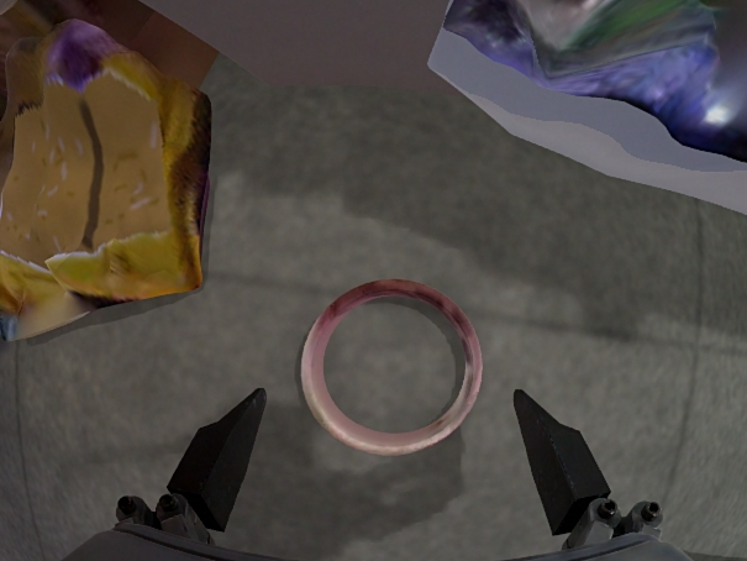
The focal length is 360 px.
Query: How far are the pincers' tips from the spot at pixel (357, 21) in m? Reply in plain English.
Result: The spot at pixel (357, 21) is located 0.149 m from the end effector's fingertips.
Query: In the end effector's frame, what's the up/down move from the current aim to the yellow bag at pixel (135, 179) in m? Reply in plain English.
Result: Seen from the wrist camera, the yellow bag sits off the gripper axis vertically, at 0.087 m up.
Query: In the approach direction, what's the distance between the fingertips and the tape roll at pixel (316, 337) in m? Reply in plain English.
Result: The approach-axis offset between the TCP and the tape roll is 0.009 m.
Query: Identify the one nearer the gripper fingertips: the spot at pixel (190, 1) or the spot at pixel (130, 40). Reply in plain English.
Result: In the comparison of the spot at pixel (190, 1) and the spot at pixel (130, 40), the gripper's nearest is the spot at pixel (190, 1).
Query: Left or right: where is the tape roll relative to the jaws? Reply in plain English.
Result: Measured against the claw, the tape roll lies left.
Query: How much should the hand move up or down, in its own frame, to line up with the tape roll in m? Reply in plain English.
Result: The gripper's vertical error to the tape roll, expressed in its own frame, is 0.014 m up.
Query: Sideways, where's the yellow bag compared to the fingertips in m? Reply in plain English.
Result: The TCP must translate sideways to align with the yellow bag, by 0.124 m to the left.
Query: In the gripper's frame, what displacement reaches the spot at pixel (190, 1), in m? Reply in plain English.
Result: The hand-frame displacement from the fingertips to the spot at pixel (190, 1) is 0.076 m to the left, 0.157 m up and 0.008 m forward.
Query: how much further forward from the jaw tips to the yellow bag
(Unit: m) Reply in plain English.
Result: The remaining forward travel before the fingers are even with the yellow bag is 0.029 m.
